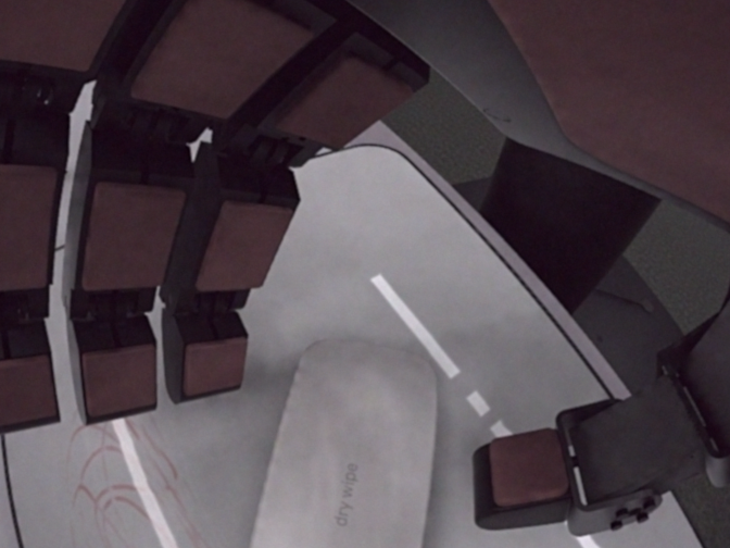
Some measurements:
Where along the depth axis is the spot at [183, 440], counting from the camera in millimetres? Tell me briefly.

142 millimeters, roughly.

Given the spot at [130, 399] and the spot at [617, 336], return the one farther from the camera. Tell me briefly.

It would be the spot at [617, 336].

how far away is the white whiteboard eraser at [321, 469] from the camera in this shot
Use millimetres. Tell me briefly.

It's about 118 millimeters away.

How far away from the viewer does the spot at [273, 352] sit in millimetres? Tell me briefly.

About 173 millimeters from the camera.

